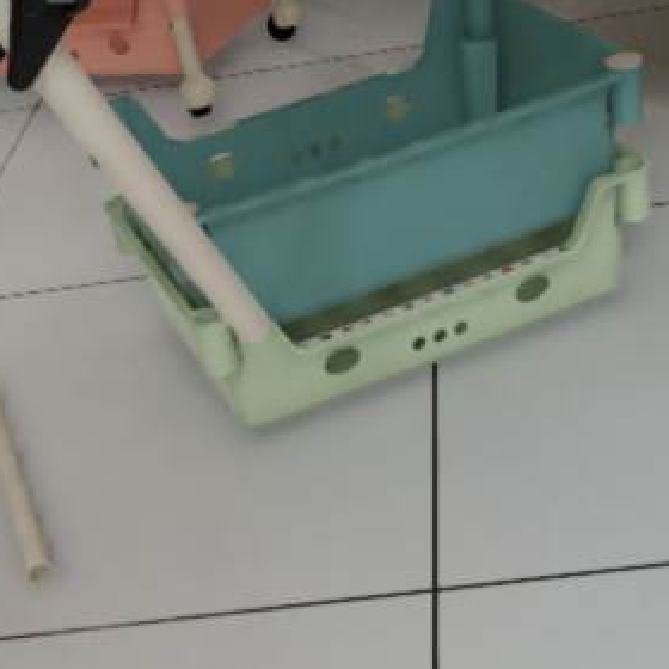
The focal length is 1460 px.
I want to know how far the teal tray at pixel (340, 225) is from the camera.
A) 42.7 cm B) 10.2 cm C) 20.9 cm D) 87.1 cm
D
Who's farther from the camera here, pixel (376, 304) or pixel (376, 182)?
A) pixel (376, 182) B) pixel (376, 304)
B
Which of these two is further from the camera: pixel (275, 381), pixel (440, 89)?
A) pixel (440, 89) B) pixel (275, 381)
A
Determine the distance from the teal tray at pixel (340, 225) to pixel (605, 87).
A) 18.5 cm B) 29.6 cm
A
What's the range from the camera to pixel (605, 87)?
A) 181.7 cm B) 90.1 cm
B
